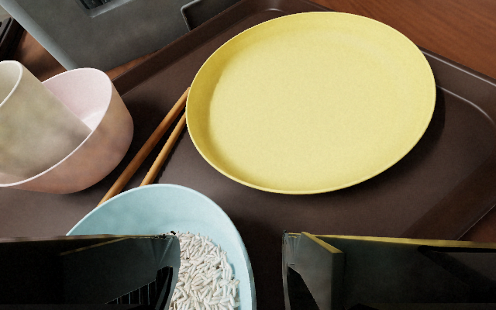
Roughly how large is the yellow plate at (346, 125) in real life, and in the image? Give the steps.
Actual size: about 18.6 cm
Edges: (186, 103), (435, 103)
Size in the image = 435 - 186 = 249 px
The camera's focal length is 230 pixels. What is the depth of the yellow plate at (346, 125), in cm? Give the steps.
Depth = focal length * actual size / size in the image = 230 * 18.6 / 249 = 17.2 cm
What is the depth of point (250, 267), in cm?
10.1
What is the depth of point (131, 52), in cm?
29.8
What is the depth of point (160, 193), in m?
0.139
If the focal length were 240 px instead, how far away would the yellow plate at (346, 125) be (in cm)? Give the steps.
Depth = focal length * actual size / size in the image = 240 * 18.6 / 249 = 17.9 cm
